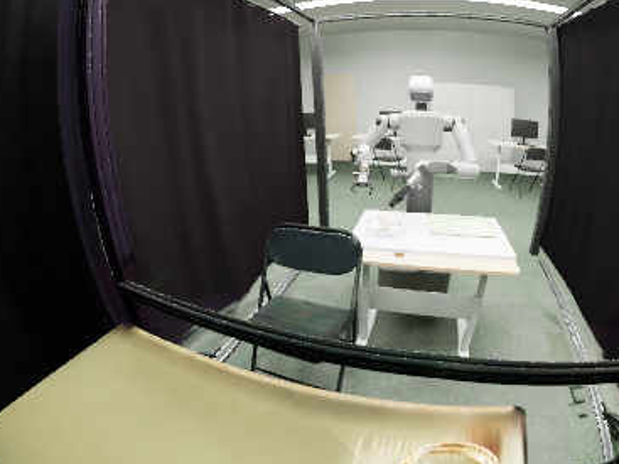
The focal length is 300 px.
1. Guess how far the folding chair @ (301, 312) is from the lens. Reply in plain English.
Around 1.247 metres.
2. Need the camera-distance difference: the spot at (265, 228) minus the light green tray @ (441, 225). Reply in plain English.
My estimate is 0.731 metres.
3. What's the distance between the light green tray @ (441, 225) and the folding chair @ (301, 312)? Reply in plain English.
About 0.861 metres apart.
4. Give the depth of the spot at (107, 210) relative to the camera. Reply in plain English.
0.829 metres or so.
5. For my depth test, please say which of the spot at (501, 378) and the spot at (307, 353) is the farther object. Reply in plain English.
That would be the spot at (307, 353).
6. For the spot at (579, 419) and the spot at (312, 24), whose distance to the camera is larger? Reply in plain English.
The farther one is the spot at (312, 24).
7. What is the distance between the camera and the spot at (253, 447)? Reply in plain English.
The depth is 0.421 metres.
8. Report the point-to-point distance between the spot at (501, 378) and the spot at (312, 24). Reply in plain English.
Somewhere around 2.711 metres.
